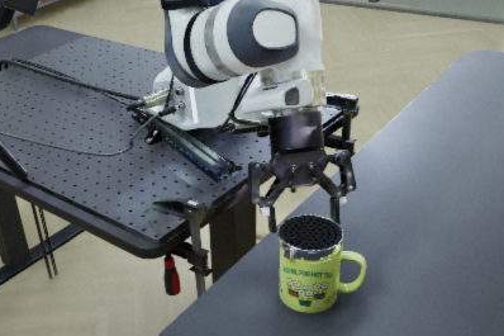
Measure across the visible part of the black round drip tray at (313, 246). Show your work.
Physical span ≈ 8.8 cm
Edges: (278, 237), (343, 237)
Span in pixels = 343 − 278 = 65 px
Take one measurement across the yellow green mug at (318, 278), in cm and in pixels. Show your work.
Physical span ≈ 11.8 cm
Edges: (280, 281), (364, 276)
Span in pixels = √((364 − 280)² + (281 − 276)²) = 84 px
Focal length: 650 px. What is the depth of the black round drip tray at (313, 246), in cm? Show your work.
Depth = focal length × physical span / span in pixels = 650 × 8.8 / 65 = 88.0 cm
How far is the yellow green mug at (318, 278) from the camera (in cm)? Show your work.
Depth = focal length × physical span / span in pixels = 650 × 11.8 / 84 = 91.3 cm
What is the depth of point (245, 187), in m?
1.203
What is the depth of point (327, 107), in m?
1.397
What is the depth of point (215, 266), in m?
1.468
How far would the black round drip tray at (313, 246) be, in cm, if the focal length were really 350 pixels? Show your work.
Depth = focal length × physical span / span in pixels = 350 × 8.8 / 65 = 47.4 cm
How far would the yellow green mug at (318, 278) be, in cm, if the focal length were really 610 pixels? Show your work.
Depth = focal length × physical span / span in pixels = 610 × 11.8 / 84 = 85.7 cm
